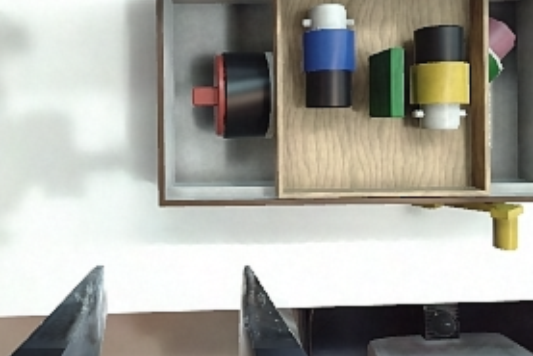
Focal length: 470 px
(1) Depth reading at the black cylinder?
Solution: Roughly 0.313 meters.
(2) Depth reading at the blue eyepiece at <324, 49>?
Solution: Roughly 0.271 meters.
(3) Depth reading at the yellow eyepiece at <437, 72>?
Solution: Roughly 0.272 meters.
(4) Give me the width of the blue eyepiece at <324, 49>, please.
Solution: I'd put it at 0.031 meters.
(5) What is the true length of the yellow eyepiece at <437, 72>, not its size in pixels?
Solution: Looks like 0.061 meters.
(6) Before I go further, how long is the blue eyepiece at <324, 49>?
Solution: I make the blue eyepiece at <324, 49> about 0.061 meters.
